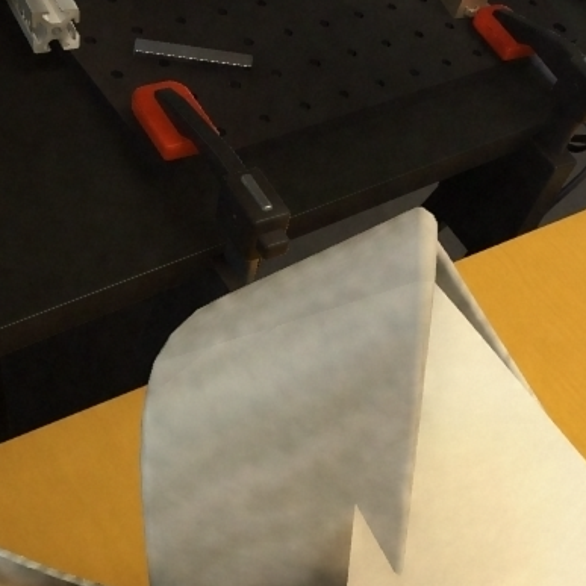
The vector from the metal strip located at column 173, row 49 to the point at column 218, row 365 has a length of 0.363 m.
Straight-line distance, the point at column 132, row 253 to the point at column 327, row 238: 1.446 m.
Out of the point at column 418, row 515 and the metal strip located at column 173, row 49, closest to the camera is the point at column 418, row 515.
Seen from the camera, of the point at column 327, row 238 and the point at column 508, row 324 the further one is the point at column 327, row 238.
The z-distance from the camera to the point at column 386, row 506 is 0.085 m.
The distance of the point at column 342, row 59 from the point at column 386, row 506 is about 0.395 m.
